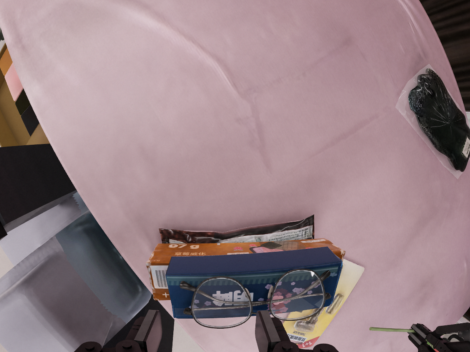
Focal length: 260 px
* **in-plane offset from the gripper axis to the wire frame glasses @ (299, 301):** right: 0.079 metres / down: 0.015 metres
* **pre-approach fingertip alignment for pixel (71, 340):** left: 0.245 metres / down: 0.187 metres
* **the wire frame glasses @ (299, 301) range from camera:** 0.202 metres
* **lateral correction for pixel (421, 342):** right
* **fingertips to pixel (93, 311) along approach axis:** 0.286 metres
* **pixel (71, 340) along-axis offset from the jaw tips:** 0.184 metres
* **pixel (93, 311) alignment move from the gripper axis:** left: 0.244 metres / down: 0.182 metres
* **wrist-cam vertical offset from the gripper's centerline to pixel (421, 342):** down: 0.147 metres
